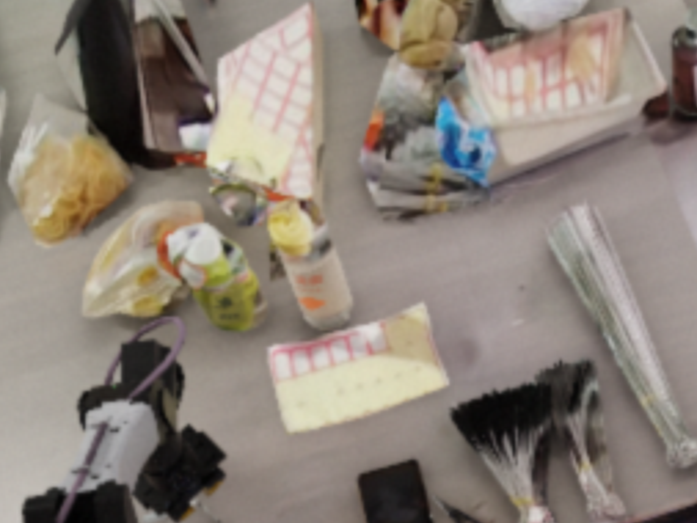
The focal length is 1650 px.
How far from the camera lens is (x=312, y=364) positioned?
6.605ft

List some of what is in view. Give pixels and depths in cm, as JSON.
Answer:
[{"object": "pale yellow sheet", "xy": [373, 350], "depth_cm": 200.7}]

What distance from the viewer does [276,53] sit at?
2.170m

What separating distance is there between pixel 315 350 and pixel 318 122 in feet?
1.042

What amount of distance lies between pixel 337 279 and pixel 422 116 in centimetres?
27.5

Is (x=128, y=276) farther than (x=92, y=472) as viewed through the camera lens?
Yes

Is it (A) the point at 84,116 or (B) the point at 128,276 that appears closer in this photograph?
(B) the point at 128,276

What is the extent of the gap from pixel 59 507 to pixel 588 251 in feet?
2.458

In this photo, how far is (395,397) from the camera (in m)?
1.969

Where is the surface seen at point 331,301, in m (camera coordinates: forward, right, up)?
(1.988, -0.019, -0.048)

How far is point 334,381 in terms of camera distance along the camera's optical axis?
6.548 ft

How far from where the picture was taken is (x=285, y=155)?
6.837 ft

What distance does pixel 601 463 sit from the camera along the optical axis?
1847mm

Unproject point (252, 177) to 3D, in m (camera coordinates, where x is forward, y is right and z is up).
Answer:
(2.071, -0.117, 0.103)

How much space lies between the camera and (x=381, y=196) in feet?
6.913

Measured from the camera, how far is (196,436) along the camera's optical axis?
1853mm

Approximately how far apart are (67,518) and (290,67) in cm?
82.3

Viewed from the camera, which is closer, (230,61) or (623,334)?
(623,334)
